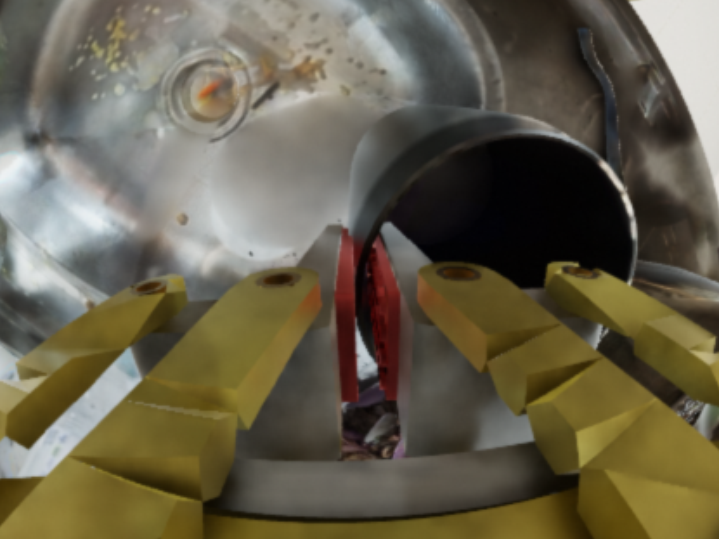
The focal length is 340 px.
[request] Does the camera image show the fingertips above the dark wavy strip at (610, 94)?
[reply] No.
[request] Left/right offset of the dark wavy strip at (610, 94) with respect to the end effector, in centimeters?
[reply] 18.3 cm to the right, more or less.
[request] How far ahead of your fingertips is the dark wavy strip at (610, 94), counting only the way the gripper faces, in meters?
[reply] That'd be 0.107 m.
